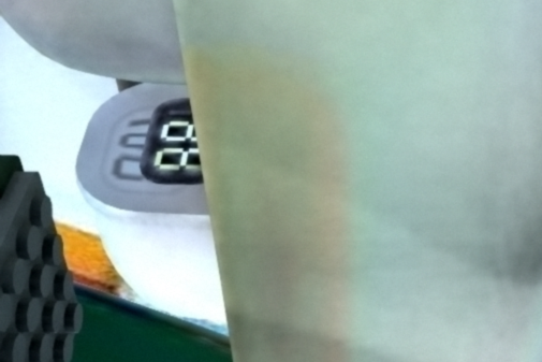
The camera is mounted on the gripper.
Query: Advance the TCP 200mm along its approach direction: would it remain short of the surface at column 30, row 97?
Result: no
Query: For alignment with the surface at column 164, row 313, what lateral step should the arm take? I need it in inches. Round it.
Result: 2in to the left
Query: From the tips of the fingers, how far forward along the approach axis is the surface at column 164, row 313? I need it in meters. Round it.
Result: 0.10m
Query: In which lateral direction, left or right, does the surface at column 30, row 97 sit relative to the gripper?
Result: left
